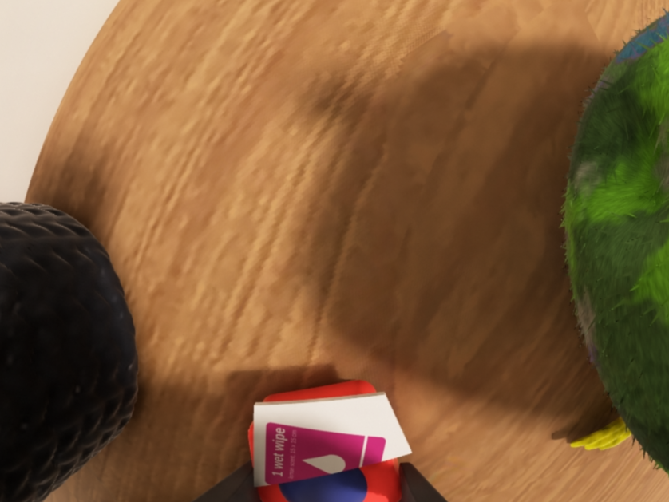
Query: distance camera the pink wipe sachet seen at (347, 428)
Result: about 71 mm
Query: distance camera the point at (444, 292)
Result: about 86 mm
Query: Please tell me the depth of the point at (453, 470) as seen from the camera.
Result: about 90 mm
